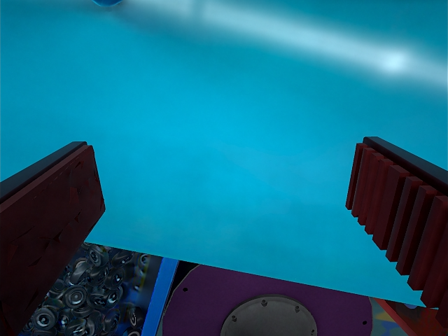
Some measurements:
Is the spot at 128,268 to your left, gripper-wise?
Yes
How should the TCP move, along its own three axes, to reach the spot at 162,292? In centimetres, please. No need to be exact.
left 7, down 23, forward 18
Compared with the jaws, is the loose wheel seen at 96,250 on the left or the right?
left
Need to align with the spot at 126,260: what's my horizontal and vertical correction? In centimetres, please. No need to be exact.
left 15, down 27
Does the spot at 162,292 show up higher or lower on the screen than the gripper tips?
Lower
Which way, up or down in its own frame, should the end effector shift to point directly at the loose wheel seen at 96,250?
down
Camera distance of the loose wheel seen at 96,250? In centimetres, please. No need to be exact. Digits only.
39
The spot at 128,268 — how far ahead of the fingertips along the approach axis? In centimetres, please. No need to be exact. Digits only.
28
